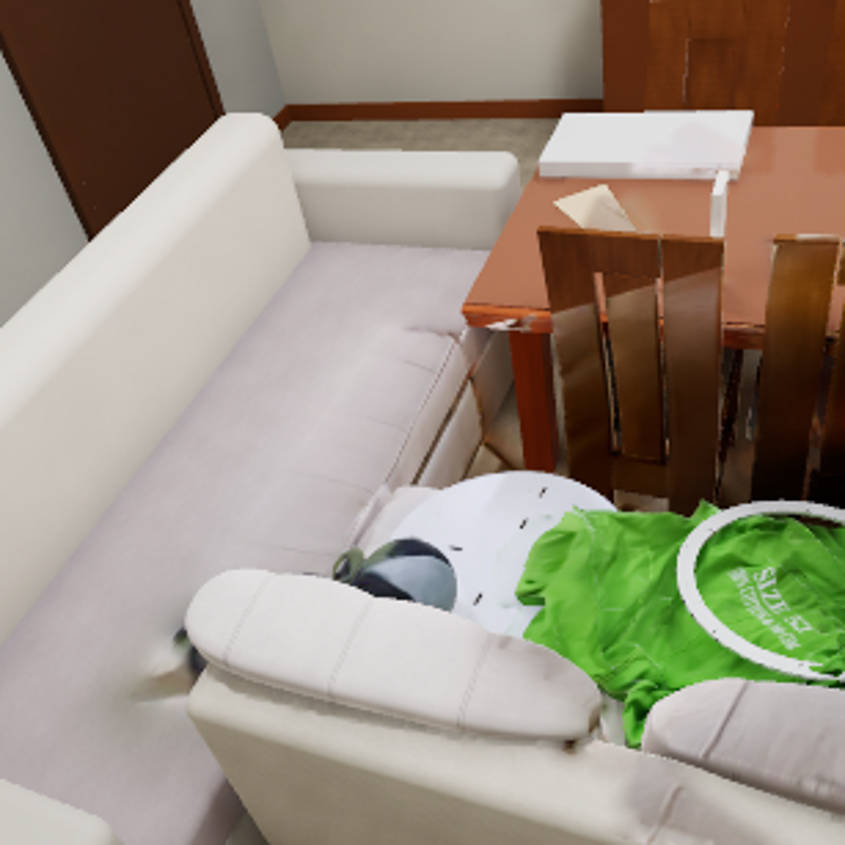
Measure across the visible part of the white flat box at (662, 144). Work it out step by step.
True span ≈ 46.2 cm
Edges: (548, 144), (747, 144)
Apparent span = 747 − 548 = 199 px
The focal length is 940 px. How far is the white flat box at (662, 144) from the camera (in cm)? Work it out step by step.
Depth = focal length × true span / apparent span = 940 × 46.2 / 199 = 218.2 cm
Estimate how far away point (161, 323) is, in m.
2.219
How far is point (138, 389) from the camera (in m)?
2.183
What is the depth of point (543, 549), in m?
1.674
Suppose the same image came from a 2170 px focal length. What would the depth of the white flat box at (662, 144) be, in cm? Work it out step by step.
Depth = focal length × true span / apparent span = 2170 × 46.2 / 199 = 503.8 cm
